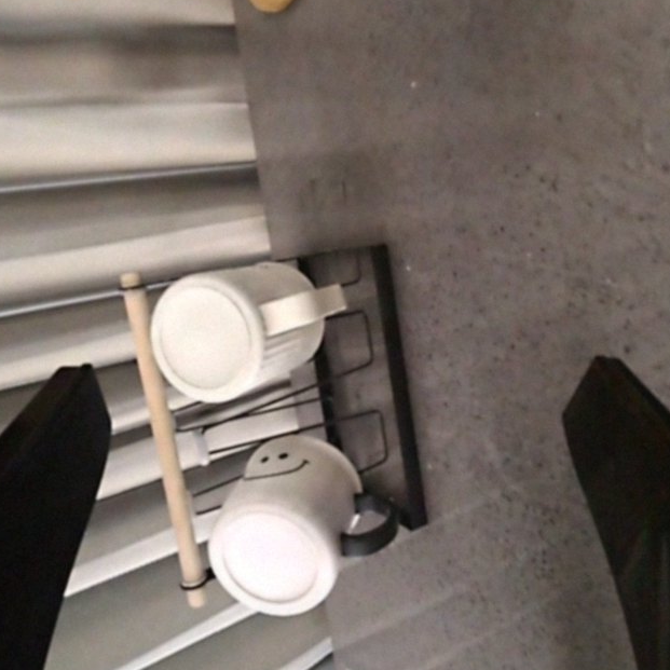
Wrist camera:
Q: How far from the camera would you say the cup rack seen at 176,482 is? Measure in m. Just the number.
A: 0.400
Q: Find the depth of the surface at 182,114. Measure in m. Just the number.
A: 0.527
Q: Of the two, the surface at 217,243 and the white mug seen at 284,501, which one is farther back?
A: surface at 217,243
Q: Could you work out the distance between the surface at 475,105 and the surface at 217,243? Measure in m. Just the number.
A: 0.331
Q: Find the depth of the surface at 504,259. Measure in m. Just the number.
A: 0.312
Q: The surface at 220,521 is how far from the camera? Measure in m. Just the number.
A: 0.359
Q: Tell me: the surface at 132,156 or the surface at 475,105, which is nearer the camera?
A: surface at 475,105
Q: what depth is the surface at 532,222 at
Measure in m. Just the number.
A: 0.290
